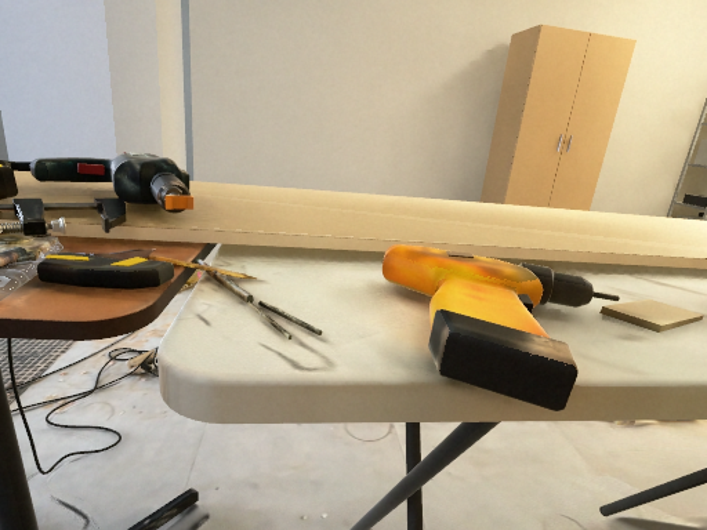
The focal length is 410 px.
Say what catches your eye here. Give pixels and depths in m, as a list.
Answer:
- bar clamp (22, 207): 0.485 m
- yellow cordless drill (521, 359): 0.282 m
- small beige block (666, 313): 0.468 m
- yellow black utility knife (58, 264): 0.377 m
- dark blue corded drill (167, 184): 0.549 m

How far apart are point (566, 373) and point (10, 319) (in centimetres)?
40.7

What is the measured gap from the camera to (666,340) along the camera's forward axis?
42.0 cm

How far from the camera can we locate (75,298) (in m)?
0.358

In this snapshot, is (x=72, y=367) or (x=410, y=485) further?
(x=72, y=367)

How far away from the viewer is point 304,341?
0.349m

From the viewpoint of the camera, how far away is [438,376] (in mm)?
318

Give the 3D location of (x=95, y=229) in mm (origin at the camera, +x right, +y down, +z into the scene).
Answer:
(-318, -43, 511)

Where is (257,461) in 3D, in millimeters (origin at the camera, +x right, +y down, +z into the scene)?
(-286, 586, 1232)

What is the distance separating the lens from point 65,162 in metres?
0.665

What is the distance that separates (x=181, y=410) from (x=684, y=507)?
1.568 m

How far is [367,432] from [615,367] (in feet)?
3.826

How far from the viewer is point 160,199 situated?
549mm

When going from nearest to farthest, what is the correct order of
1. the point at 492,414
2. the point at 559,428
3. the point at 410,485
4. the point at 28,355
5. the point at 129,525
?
the point at 492,414 → the point at 410,485 → the point at 129,525 → the point at 559,428 → the point at 28,355

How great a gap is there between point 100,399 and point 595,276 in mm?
1528

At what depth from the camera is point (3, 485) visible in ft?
2.117

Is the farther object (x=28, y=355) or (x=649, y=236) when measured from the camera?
(x=28, y=355)

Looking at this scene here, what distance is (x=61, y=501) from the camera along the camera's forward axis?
1040 millimetres
